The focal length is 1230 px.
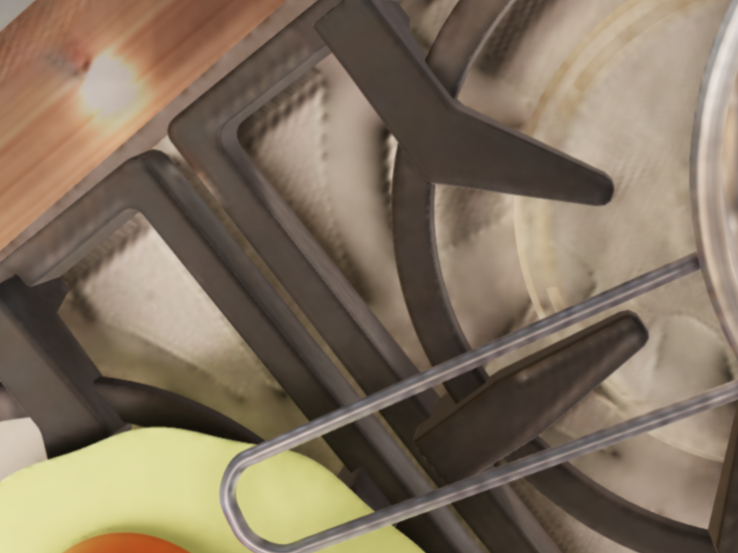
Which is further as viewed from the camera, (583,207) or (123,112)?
(123,112)

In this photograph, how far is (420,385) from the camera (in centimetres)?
16.0

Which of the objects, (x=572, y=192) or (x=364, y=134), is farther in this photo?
(x=364, y=134)

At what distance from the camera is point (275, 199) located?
0.20m

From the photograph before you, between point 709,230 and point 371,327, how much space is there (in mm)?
69

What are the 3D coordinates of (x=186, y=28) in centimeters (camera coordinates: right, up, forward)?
(-3.2, 4.3, 21.4)

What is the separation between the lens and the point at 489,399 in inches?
7.37

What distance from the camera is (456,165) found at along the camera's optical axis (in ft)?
0.59

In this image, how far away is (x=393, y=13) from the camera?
0.615 feet

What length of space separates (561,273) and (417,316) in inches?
0.95

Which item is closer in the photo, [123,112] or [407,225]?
[407,225]

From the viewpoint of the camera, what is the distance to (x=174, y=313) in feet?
0.70

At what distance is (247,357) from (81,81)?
58 mm

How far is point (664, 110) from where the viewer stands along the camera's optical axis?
18.7 cm

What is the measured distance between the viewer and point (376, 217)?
0.20m

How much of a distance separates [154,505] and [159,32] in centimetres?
8.2

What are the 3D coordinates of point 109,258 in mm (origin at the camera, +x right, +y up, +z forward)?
(-45, 3, 212)

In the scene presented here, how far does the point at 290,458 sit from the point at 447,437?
25 millimetres

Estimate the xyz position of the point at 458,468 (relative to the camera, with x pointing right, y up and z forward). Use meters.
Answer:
(0.014, -0.030, 0.190)

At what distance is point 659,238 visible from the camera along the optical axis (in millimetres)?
191

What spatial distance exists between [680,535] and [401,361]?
0.05 metres
